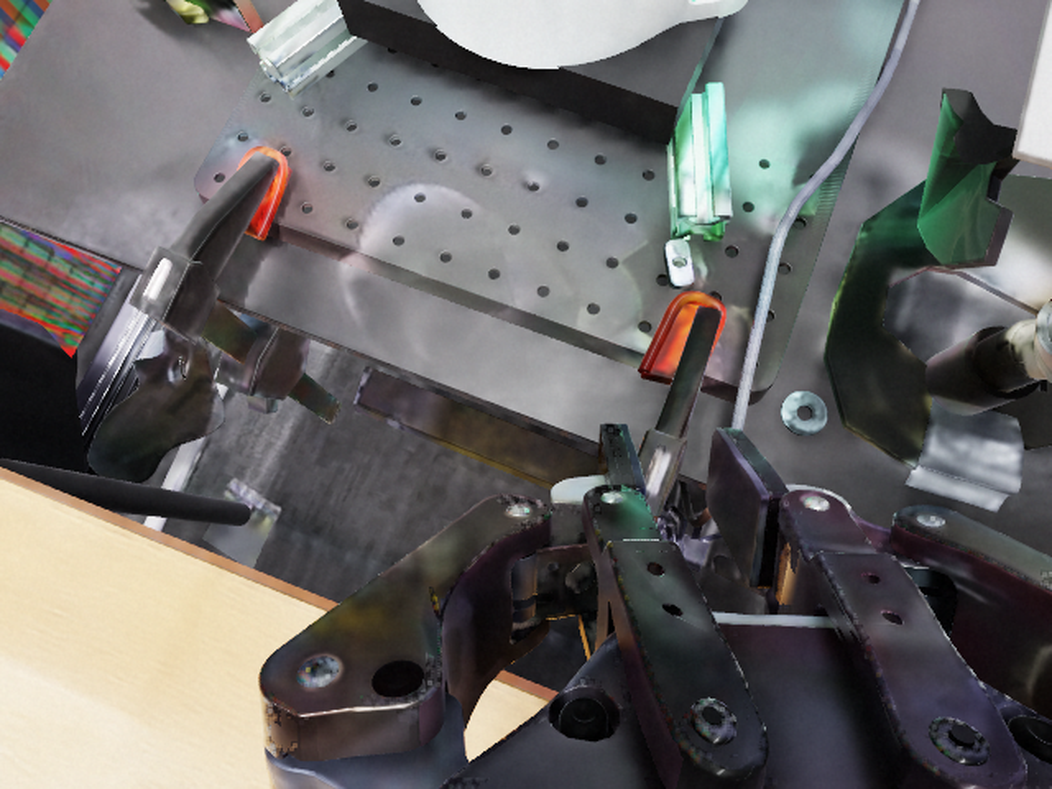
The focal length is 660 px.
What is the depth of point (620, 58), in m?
0.29
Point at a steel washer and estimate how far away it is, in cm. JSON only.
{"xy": [786, 410], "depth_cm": 30.9}
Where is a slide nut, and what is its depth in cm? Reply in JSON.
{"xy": [679, 280], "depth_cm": 31.0}
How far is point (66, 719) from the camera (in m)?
0.28
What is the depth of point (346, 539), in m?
1.14
